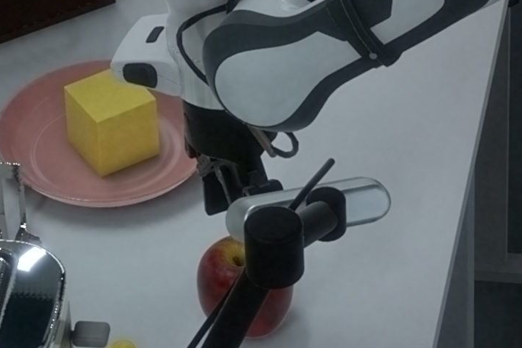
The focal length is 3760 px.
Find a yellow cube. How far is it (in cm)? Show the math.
Location: (121, 122)
Edge pixels: (94, 74), (130, 165)
Span in the image = sqrt((130 - 94)^2 + (165 - 74)^2) = 98 px
Physical span ≈ 8.5 cm
Distance = focal length * physical span / span in the image = 3760 * 8.5 / 98 = 326.1 cm
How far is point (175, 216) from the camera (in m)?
3.224
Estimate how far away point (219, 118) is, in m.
2.937
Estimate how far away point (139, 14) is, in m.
3.442
